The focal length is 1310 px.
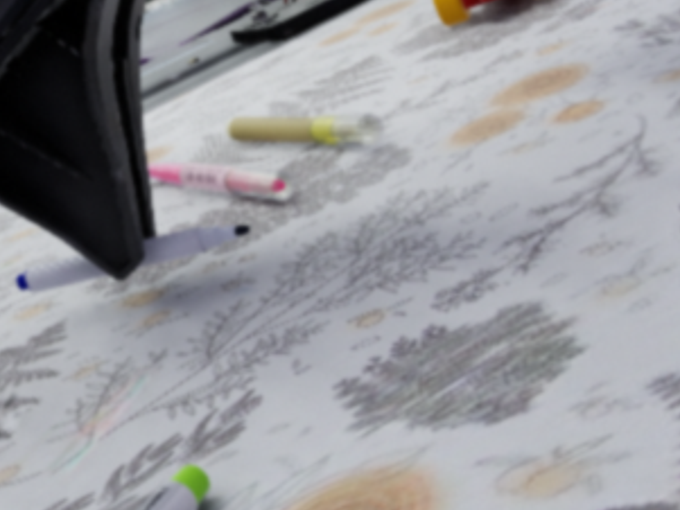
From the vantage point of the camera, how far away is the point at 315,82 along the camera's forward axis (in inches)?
26.99

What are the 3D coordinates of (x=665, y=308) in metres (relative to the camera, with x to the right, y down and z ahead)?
(0.075, 0.012, 0.301)

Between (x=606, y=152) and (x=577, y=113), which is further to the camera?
(x=577, y=113)

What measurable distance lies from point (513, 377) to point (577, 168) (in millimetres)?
131

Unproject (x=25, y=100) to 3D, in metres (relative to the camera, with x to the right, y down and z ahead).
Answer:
(-0.102, -0.050, 0.423)

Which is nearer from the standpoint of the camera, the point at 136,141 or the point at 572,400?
the point at 572,400

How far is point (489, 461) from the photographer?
26.8 centimetres

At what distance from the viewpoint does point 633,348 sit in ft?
0.948

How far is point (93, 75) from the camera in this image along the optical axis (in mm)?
402

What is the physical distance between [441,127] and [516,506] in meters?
0.281

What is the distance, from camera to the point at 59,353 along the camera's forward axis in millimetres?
433

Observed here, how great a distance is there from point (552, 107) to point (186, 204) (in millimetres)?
163

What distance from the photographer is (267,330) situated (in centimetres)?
38.1

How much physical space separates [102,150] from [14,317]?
0.320 feet

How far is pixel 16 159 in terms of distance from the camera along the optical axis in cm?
43.3

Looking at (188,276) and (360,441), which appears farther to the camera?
(188,276)

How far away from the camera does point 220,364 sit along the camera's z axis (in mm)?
371
